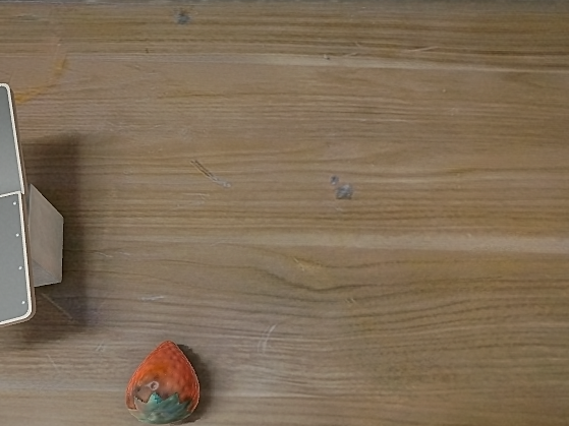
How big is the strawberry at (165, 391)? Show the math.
Real size ~ 4.2 cm
Edge pixels: (139, 365), (189, 415)
Size in the image = sqrt((189 - 139)**2 + (415 - 365)**2) = 71 px
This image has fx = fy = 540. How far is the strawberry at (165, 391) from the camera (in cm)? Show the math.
Depth = focal length * real size / size in the image = 540 * 4.2 / 71 = 31.9 cm
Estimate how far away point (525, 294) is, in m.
0.38
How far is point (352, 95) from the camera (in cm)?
46.6
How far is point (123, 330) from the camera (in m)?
0.37
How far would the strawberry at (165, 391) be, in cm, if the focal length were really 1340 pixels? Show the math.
Depth = focal length * real size / size in the image = 1340 * 4.2 / 71 = 79.3 cm
